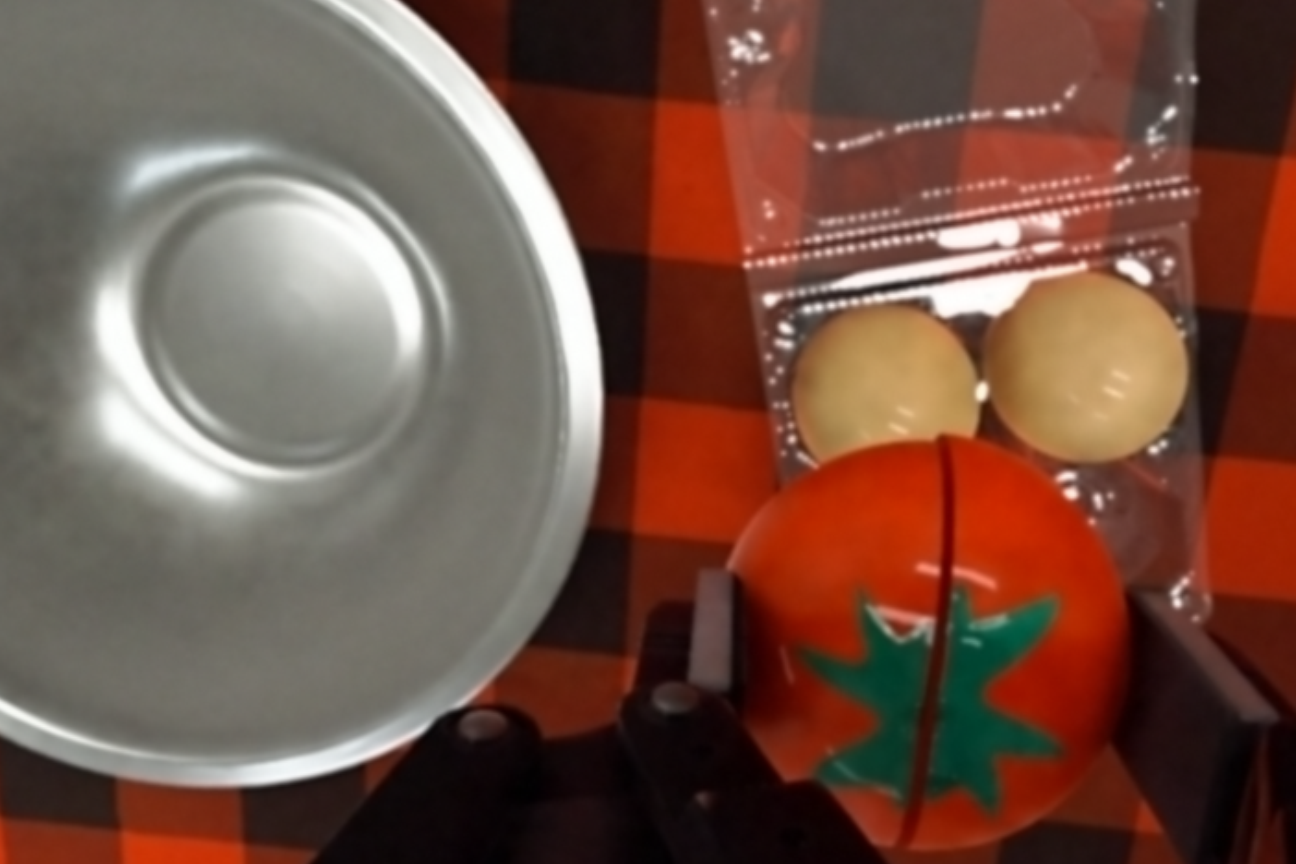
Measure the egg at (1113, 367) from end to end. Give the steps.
True span: about 4.5 cm
Edges: (984, 367), (1187, 367)
Apparent span = 1187 - 984 = 203 px
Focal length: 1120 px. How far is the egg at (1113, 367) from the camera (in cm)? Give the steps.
Depth = focal length * true span / apparent span = 1120 * 4.5 / 203 = 24.8 cm
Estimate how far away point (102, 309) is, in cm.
31.4
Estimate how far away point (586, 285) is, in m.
0.235
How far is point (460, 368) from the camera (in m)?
0.313
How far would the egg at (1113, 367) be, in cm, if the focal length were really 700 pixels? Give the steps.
Depth = focal length * true span / apparent span = 700 * 4.5 / 203 = 15.5 cm
